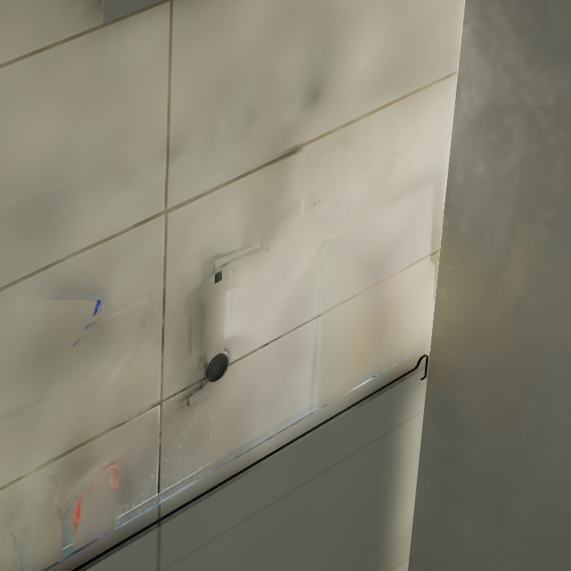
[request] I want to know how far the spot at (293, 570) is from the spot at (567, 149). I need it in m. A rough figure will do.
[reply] approximately 0.9 m
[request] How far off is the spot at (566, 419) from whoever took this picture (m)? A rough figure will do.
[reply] approximately 3.8 m
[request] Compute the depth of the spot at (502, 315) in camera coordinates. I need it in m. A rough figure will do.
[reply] approximately 3.8 m
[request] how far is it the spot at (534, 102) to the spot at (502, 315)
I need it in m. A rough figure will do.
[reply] approximately 0.4 m
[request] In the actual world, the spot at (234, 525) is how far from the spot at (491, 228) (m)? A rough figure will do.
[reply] approximately 0.6 m
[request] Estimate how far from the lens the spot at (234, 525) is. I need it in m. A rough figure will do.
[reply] approximately 3.8 m
